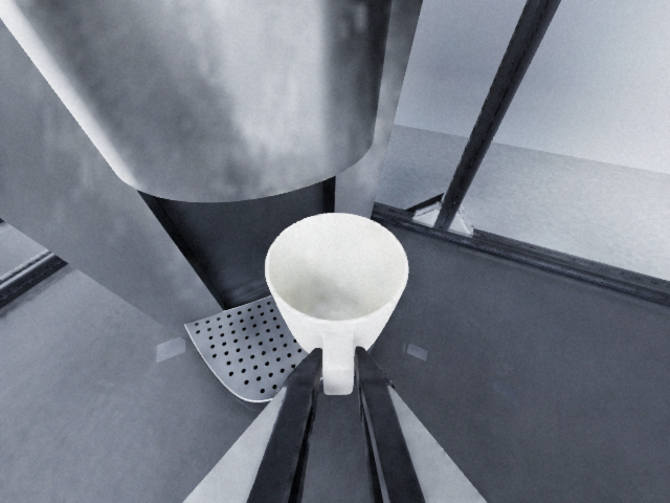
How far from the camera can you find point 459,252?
0.32 meters

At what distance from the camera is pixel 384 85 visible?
0.15 meters

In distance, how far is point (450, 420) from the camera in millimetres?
202

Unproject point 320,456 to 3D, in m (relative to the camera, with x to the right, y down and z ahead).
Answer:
(-0.011, 0.157, 0.186)

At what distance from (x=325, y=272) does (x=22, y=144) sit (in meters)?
0.17

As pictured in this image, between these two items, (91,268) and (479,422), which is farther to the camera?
(479,422)

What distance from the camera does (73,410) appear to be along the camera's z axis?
20.4 centimetres

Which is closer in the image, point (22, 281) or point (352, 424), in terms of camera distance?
point (352, 424)

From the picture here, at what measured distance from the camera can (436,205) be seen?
1.052ft

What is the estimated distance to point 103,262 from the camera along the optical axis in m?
0.14

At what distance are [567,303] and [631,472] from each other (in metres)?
0.15

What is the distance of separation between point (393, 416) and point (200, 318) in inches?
7.79

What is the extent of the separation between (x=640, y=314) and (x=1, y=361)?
2.142ft

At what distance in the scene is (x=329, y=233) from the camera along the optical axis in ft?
0.56

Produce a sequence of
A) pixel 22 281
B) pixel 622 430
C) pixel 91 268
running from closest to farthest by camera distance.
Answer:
pixel 91 268 → pixel 622 430 → pixel 22 281

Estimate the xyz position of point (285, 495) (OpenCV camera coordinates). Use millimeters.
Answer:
(-13, 62, 61)

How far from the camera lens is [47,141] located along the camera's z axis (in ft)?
0.31
